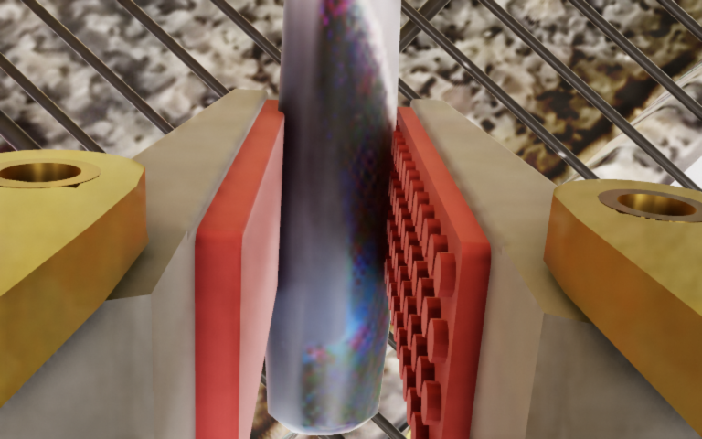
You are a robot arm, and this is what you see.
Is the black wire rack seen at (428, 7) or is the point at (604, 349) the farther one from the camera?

Depth comparison of the black wire rack seen at (428, 7) and the point at (604, 349): the farther is the black wire rack seen at (428, 7).

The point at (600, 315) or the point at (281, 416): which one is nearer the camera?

When the point at (600, 315) and the point at (281, 416) are compared by distance to the camera, the closer is the point at (600, 315).

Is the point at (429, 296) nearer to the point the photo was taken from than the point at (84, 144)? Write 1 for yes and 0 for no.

1

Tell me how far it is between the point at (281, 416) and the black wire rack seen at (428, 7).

Measured in 3D, the distance from the point at (281, 416) to the black wire rack seen at (428, 7) is 18.1 centimeters.

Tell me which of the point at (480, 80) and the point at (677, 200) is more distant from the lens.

Comparing how far the point at (480, 80) and the point at (677, 200) are from the camera, the farther is the point at (480, 80).

